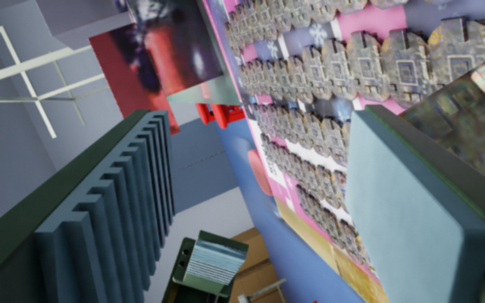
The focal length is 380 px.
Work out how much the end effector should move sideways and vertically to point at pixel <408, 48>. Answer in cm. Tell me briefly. Move 10.5 cm right and 0.3 cm up to align with pixel <408, 48>.
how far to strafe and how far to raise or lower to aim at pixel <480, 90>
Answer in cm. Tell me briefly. Shift it 6.8 cm right and 0.8 cm up.
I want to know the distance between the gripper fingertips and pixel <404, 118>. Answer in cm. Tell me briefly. The fingertips are 6.0 cm from pixel <404, 118>.
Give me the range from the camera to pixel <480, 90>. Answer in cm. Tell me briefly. I'd estimate 11.5 cm.
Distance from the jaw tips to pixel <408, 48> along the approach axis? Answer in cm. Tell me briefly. 18.9 cm along the approach axis.
